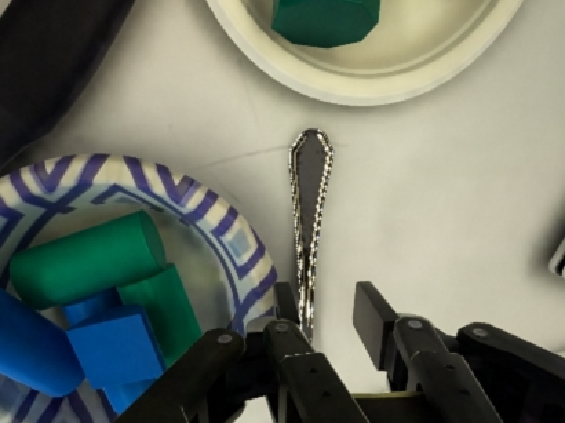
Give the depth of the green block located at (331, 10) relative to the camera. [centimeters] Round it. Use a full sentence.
Seen from the camera, the green block located at (331, 10) lies at a depth of 14 cm.
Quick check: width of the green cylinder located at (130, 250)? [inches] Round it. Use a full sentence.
Width-wise, the green cylinder located at (130, 250) comes in at 1 in.
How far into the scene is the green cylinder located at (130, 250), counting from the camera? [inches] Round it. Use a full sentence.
The depth of the green cylinder located at (130, 250) is 6 in.
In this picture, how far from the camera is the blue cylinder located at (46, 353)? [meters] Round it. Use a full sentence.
Relative to the camera, the blue cylinder located at (46, 353) sits at a depth of 0.17 m.
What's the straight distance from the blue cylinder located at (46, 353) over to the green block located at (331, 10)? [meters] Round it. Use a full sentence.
The green block located at (331, 10) lies at a distance from the blue cylinder located at (46, 353) of about 0.18 m.
